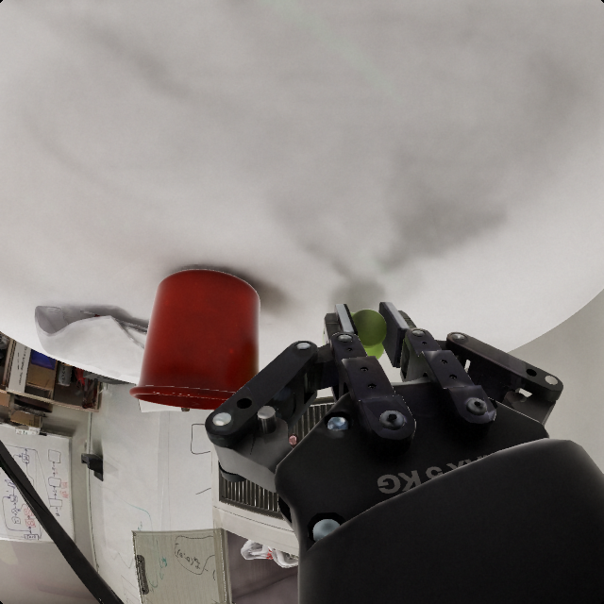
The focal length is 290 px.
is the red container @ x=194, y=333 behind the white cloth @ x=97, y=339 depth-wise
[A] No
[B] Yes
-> [A]
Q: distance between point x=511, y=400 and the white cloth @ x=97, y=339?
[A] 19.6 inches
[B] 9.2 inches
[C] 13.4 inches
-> [C]
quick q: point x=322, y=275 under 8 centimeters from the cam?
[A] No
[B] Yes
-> [A]
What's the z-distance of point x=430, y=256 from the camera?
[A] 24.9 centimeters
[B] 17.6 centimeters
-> [B]
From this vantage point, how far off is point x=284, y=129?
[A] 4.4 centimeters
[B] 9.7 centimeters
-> [B]
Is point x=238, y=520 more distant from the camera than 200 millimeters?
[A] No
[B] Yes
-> [B]
